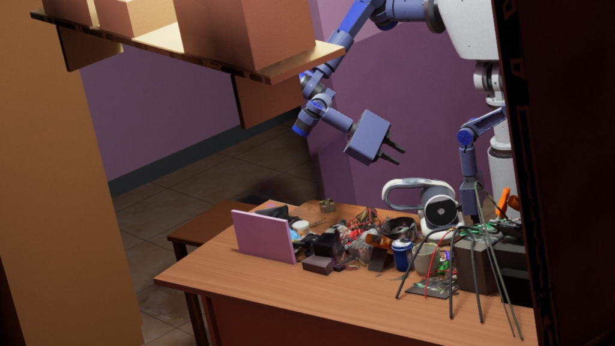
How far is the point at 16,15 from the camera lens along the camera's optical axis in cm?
520.2

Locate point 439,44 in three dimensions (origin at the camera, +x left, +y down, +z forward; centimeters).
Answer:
(-53.6, -52.4, 611.7)

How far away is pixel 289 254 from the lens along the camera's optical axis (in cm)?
466.1

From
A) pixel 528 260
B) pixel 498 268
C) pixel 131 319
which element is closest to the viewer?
pixel 528 260

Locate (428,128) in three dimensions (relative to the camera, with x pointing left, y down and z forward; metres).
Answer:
(-0.497, -0.181, 6.179)

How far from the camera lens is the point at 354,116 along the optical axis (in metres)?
5.925

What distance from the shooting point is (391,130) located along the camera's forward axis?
605.9 cm

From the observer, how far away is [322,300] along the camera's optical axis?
4.415 m

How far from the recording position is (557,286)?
381.3 centimetres

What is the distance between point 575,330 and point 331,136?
7.327 ft

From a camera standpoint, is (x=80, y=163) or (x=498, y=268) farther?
(x=80, y=163)

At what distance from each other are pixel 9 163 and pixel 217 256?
949 millimetres

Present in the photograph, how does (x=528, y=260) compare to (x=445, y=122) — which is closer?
(x=528, y=260)

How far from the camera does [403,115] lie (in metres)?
6.080

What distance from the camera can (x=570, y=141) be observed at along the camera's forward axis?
3730 mm

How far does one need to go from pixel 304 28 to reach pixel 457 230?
101.1 cm

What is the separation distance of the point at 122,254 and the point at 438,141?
4.676 feet
